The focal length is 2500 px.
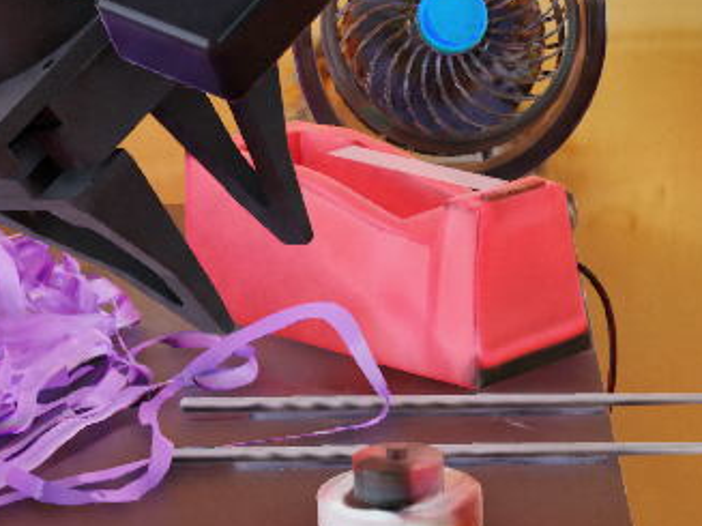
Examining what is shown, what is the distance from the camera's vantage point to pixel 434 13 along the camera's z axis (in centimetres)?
102.6

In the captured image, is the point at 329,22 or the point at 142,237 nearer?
the point at 142,237

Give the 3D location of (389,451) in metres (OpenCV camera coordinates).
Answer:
(0.011, 0.056, 0.743)

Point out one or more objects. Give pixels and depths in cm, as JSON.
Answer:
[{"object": "black desk fan", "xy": [404, 44], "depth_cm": 102.7}, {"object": "thin rod", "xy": [518, 456], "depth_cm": 80.3}]

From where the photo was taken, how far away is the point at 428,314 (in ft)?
2.90

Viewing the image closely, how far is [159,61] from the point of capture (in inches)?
24.18

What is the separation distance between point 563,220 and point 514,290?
0.03 meters

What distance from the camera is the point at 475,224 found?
2.836 feet

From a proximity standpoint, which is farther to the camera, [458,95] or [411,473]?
[458,95]

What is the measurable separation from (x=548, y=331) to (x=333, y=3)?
20.5 cm

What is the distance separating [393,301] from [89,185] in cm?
25.0

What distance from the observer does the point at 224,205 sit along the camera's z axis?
94.8 centimetres

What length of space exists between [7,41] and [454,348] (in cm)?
26.3

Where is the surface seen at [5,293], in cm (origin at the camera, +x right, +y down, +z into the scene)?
(-12.3, 1.1, 89.9)

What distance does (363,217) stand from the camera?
90.0 cm

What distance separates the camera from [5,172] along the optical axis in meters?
0.65

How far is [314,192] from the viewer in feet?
3.00

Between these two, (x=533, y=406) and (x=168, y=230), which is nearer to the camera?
(x=168, y=230)
